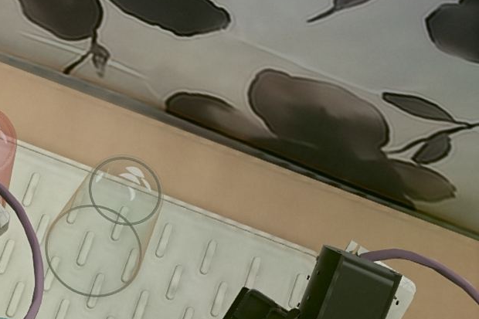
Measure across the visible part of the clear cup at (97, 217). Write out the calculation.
Physical span ≈ 7.9 cm
Edge pixels: (70, 198), (145, 253)
Span in pixels = √((145 - 70)² + (253 - 198)²) = 93 px
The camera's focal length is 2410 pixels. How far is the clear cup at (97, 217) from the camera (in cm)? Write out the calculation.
Distance = focal length · physical span / span in pixels = 2410 · 7.9 / 93 = 204.7 cm
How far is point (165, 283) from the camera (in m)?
2.074
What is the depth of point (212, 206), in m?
2.111
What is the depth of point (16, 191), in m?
2.080
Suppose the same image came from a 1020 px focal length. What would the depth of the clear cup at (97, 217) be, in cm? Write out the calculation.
Distance = focal length · physical span / span in pixels = 1020 · 7.9 / 93 = 86.6 cm
